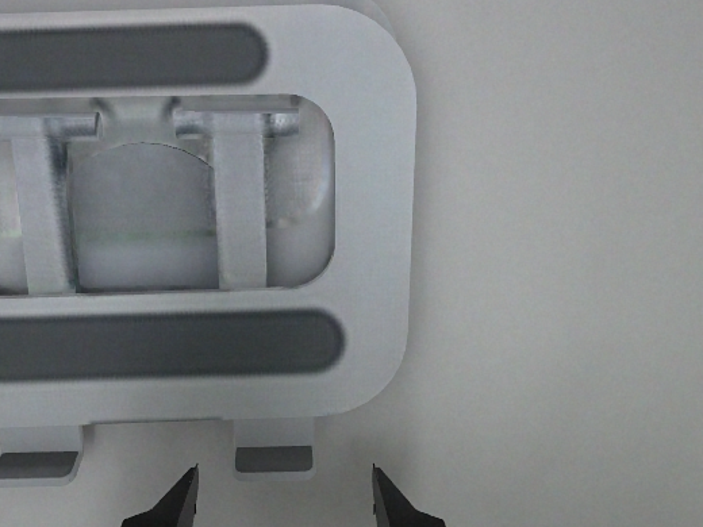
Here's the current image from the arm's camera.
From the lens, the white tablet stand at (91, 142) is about 18.3 centimetres away.
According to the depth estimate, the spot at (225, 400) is 19.5 centimetres from the camera.
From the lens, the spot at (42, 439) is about 19.2 centimetres away.
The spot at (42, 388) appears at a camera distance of 18.8 centimetres.
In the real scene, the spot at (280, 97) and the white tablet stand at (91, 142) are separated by 5.6 centimetres, point to point.
